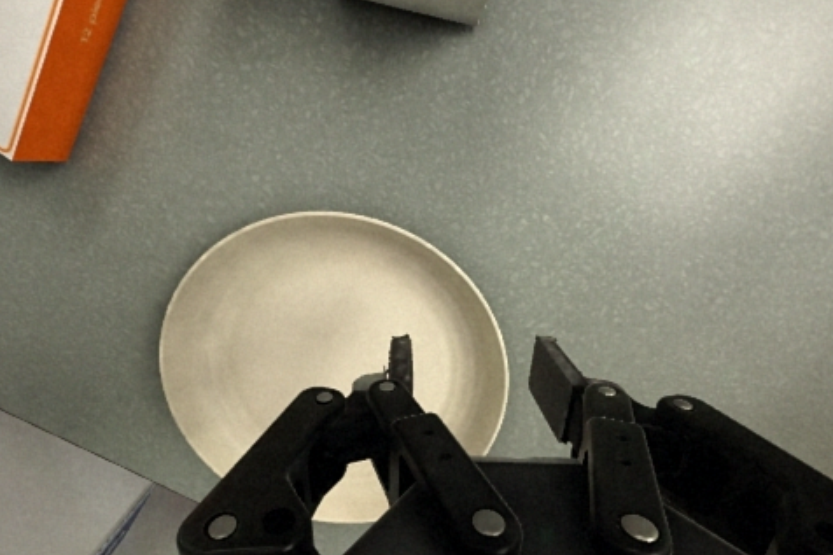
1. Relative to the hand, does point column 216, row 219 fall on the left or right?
left
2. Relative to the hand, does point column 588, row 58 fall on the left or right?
right
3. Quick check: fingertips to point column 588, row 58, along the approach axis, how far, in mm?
139
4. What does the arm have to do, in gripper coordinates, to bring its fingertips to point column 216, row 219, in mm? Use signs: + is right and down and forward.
-160, -35, 143
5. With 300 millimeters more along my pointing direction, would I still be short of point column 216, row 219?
no
